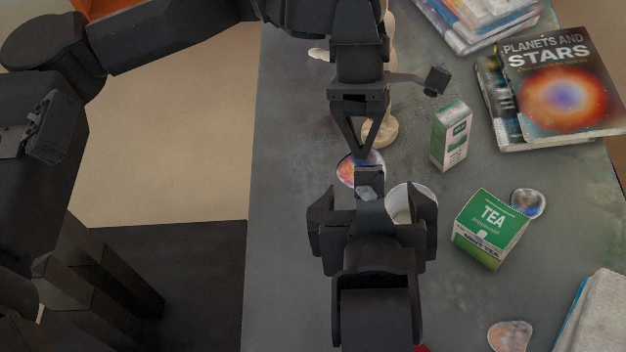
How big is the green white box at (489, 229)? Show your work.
True size ≈ 8.8 cm
Edge pixels: (462, 209), (513, 246)
Size in the image = √((513 − 462)² + (246 − 209)²) = 63 px
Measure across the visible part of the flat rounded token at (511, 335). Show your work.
True size ≈ 5.8 cm
Edge pixels: (488, 335), (531, 335)
Size in the image = 531 − 488 = 43 px
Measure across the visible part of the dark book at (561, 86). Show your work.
True size ≈ 17.6 cm
Edge pixels: (513, 103), (607, 71)
Size in the image = √((607 − 513)² + (103 − 71)²) = 99 px
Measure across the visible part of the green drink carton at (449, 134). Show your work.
True size ≈ 6.6 cm
Edge pixels: (430, 132), (468, 137)
Size in the image = √((468 − 430)² + (137 − 132)²) = 38 px
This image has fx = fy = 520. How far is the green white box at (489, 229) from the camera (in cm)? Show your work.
Depth = focal length × true size / size in the image = 520 × 8.8 / 63 = 72.6 cm
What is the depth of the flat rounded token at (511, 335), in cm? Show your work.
Depth = focal length × true size / size in the image = 520 × 5.8 / 43 = 70.1 cm
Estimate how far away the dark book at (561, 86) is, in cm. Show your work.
Depth = focal length × true size / size in the image = 520 × 17.6 / 99 = 92.4 cm
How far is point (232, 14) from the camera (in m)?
0.86
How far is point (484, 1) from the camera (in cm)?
100.1
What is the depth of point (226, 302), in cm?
136.7
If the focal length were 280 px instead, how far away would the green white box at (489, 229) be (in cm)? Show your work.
Depth = focal length × true size / size in the image = 280 × 8.8 / 63 = 39.1 cm
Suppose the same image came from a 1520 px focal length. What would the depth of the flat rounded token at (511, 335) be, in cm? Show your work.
Depth = focal length × true size / size in the image = 1520 × 5.8 / 43 = 205.0 cm
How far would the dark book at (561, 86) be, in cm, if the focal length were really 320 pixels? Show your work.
Depth = focal length × true size / size in the image = 320 × 17.6 / 99 = 56.9 cm
